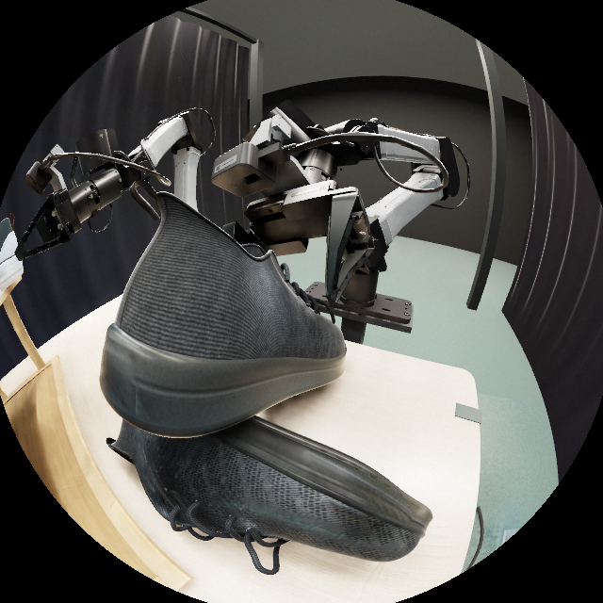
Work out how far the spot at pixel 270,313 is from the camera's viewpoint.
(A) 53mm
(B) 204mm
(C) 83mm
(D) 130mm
D
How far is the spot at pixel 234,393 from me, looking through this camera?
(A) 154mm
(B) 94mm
B
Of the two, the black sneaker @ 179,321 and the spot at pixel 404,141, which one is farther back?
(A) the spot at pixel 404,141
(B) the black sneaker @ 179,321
A
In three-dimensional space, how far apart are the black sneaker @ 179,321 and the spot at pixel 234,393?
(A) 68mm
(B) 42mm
B
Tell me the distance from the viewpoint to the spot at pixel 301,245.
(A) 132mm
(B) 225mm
B
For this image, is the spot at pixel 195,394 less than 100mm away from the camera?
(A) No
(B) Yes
B
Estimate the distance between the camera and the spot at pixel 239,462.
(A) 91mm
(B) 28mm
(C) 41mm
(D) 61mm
A
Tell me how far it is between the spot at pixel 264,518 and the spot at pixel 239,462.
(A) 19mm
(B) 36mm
B
